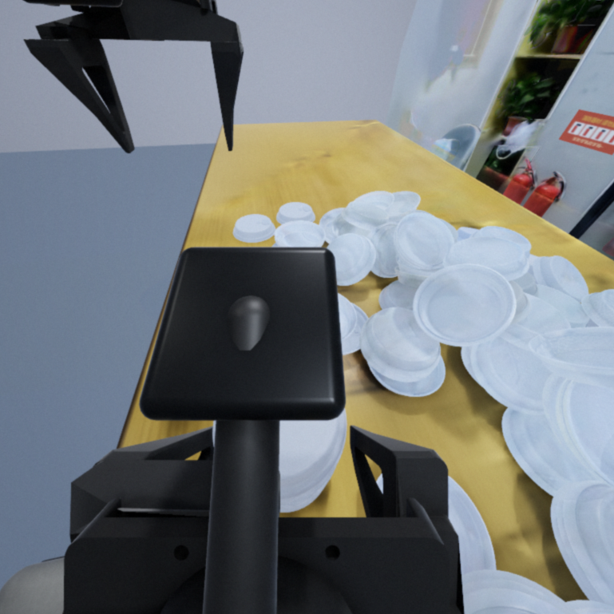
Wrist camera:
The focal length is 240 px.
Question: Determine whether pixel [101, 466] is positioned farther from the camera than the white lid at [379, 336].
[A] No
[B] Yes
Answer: [A] No

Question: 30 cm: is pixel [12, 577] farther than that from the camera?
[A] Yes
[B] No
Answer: [A] Yes

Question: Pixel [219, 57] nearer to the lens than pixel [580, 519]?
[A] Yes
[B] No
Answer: [A] Yes

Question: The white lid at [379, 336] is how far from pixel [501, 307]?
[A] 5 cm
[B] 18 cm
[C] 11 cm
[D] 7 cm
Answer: [C] 11 cm

